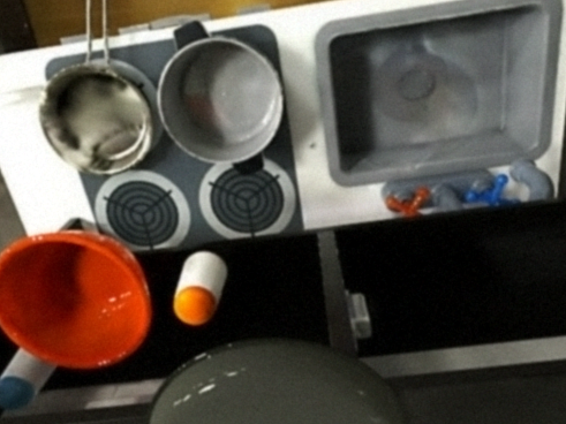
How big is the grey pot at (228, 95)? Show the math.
Actual size ≈ 12.5 cm
Edges: (162, 74), (280, 122)
Size in pixels = √((280 - 162)² + (122 - 74)²) = 127 px
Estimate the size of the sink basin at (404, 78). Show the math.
Actual size ≈ 25.7 cm
Edges: (320, 103), (557, 71)
Size in pixels = √((557 - 320)² + (103 - 71)²) = 239 px
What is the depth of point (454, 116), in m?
0.59
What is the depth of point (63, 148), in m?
0.52
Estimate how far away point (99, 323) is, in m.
0.36
